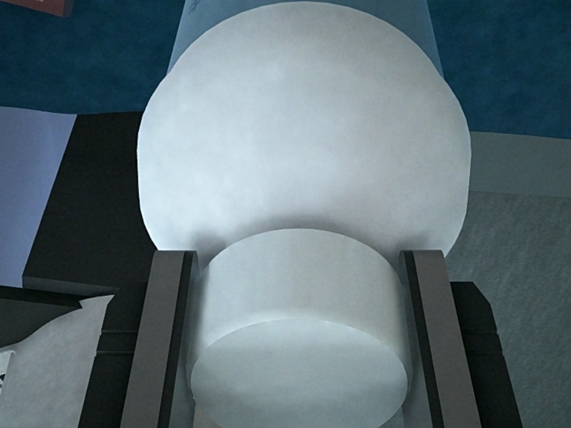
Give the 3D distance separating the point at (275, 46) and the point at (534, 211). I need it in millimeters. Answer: My estimate is 1349 millimetres.
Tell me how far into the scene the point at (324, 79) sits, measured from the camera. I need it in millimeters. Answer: Close to 129 millimetres.
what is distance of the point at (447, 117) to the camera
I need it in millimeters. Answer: The point at (447, 117) sits about 140 millimetres away.
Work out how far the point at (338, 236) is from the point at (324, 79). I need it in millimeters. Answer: I get 27 millimetres.
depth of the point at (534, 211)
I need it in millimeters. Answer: It's about 1403 millimetres away.
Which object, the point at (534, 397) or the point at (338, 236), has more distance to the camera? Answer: The farther one is the point at (534, 397).
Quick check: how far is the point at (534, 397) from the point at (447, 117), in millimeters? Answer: Just about 1807 millimetres.
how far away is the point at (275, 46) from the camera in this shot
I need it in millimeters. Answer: Maybe 134 millimetres.
